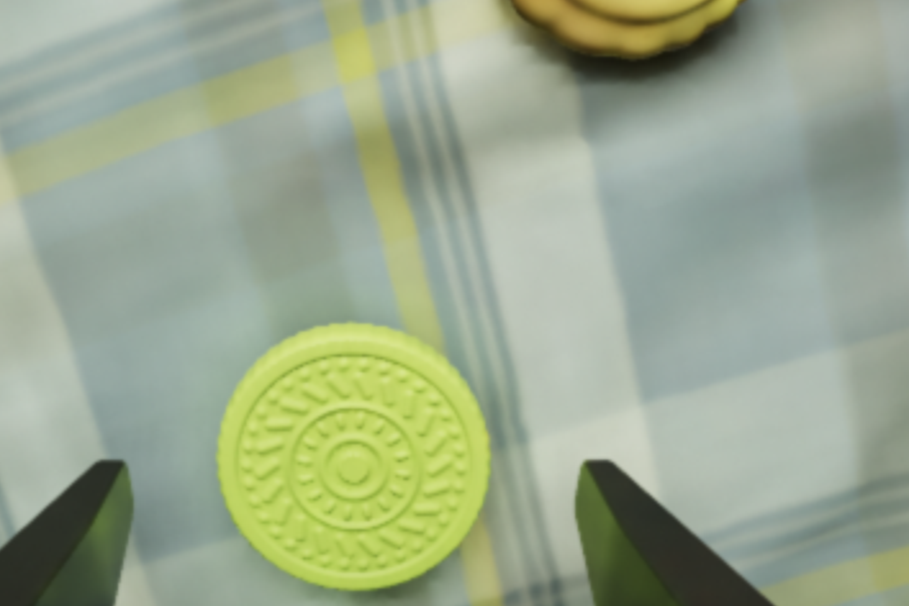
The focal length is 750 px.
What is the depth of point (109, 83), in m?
0.12
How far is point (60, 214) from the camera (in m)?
0.12
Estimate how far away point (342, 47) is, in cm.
11.5
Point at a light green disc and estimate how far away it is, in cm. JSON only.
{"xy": [314, 445], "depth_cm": 11.9}
